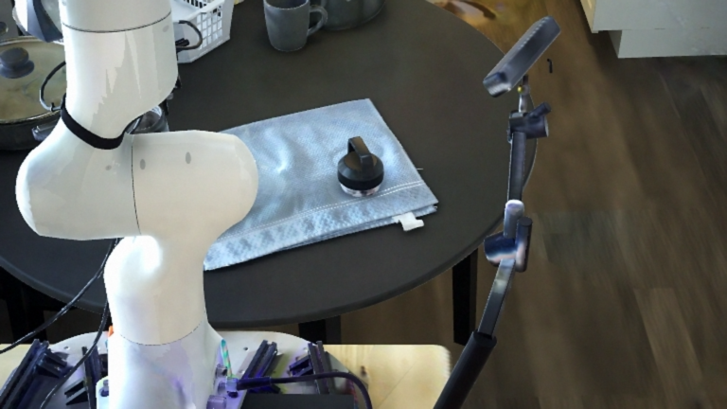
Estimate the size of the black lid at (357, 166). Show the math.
True size: about 7.9 cm
Edges: (340, 159), (383, 178)
Size in pixels = sqrt((383 - 340)^2 + (178 - 159)^2) = 47 px
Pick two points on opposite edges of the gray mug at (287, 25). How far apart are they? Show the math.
True size: about 11.1 cm
Edges: (266, 25), (323, 25)
Size in pixels = 323 - 266 = 57 px
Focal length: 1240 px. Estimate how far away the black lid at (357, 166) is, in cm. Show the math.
Depth = focal length * true size / size in pixels = 1240 * 7.9 / 47 = 208.4 cm
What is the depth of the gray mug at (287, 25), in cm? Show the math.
Depth = focal length * true size / size in pixels = 1240 * 11.1 / 57 = 241.5 cm
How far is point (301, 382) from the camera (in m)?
1.608
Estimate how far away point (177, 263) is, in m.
1.346
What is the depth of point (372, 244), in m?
1.984
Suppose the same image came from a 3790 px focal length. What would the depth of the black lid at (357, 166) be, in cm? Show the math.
Depth = focal length * true size / size in pixels = 3790 * 7.9 / 47 = 637.0 cm
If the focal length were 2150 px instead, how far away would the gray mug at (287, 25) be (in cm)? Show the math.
Depth = focal length * true size / size in pixels = 2150 * 11.1 / 57 = 418.7 cm
